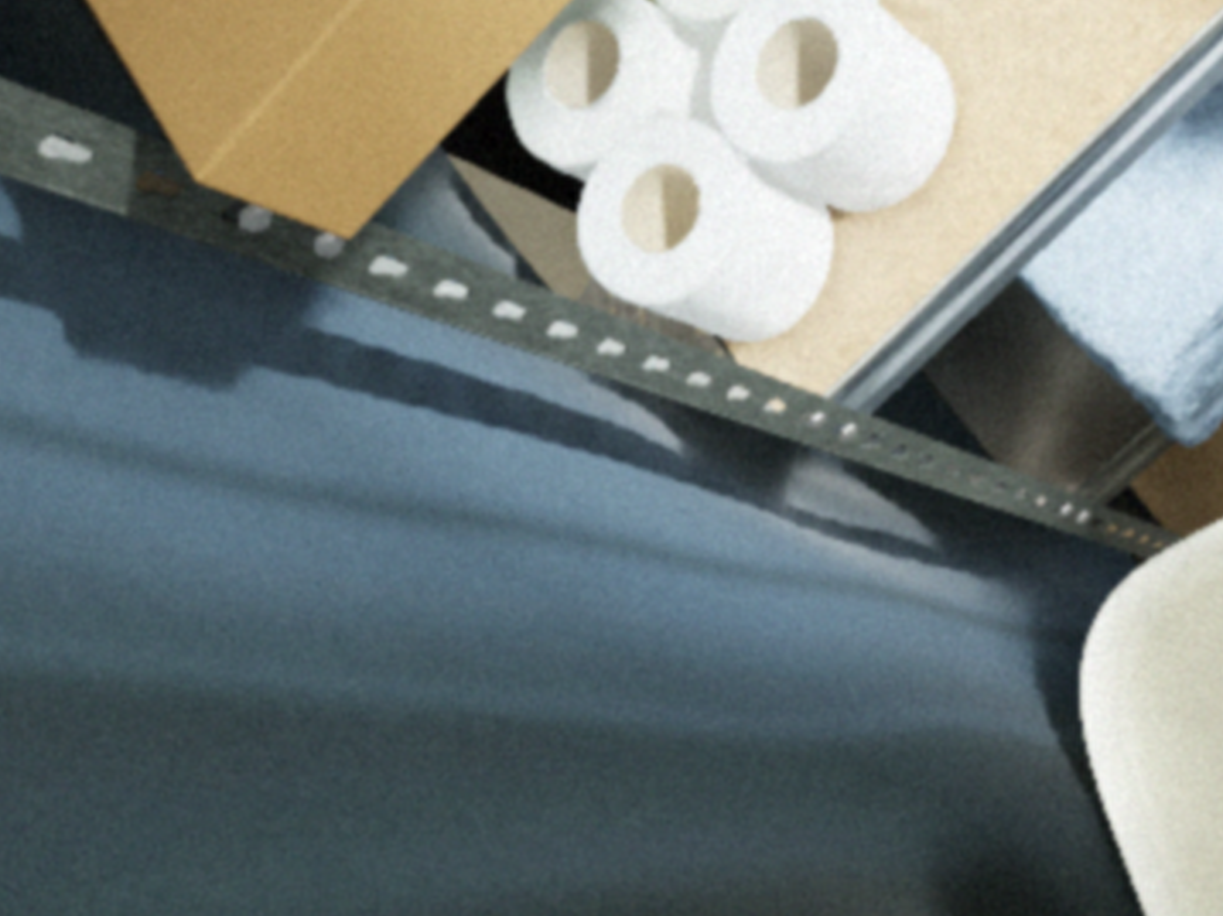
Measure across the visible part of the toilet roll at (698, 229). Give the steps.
Actual size: about 14.1 cm
Edges: (591, 176), (819, 290)
Size in the image = sqrt((819 - 591)^2 + (290 - 176)^2) = 255 px
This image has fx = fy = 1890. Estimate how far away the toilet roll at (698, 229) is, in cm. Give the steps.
Depth = focal length * actual size / size in the image = 1890 * 14.1 / 255 = 104.5 cm
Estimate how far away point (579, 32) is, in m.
1.07
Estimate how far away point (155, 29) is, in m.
0.61
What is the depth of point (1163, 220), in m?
1.18
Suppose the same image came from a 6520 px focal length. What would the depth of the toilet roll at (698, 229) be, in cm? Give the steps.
Depth = focal length * actual size / size in the image = 6520 * 14.1 / 255 = 360.5 cm
